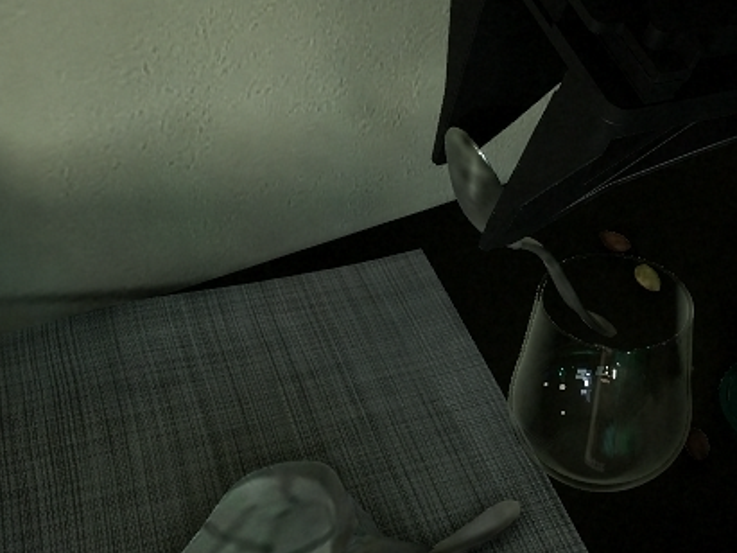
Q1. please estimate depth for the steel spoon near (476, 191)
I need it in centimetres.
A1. 34.1 centimetres

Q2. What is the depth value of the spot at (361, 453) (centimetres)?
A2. 60.4 centimetres

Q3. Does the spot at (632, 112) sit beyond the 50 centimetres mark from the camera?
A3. no

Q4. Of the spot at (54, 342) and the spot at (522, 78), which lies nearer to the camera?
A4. the spot at (522, 78)

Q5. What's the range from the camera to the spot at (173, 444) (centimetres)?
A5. 61.1 centimetres

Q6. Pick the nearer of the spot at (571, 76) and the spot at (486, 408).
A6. the spot at (571, 76)

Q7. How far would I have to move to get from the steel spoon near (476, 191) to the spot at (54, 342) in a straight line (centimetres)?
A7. 40.3 centimetres

